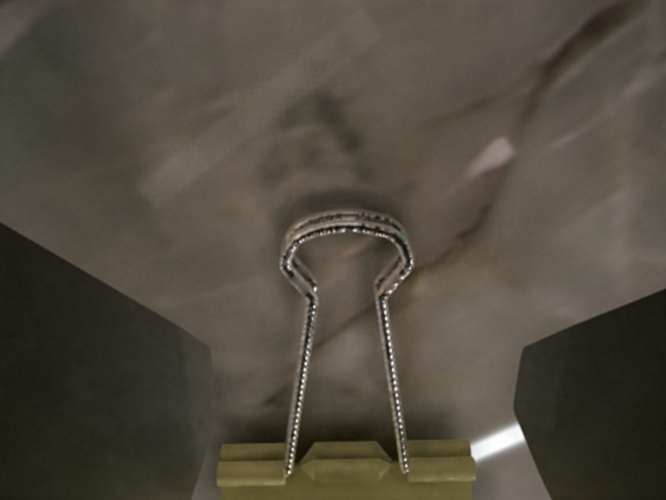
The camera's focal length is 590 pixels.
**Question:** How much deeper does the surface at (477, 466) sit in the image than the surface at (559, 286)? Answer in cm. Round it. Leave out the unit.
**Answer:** 3

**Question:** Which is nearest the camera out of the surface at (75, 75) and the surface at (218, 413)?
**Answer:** surface at (75, 75)

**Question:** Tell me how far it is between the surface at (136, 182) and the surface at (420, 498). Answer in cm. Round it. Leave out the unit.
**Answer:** 8

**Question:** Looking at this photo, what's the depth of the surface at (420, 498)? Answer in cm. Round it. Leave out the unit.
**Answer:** 12

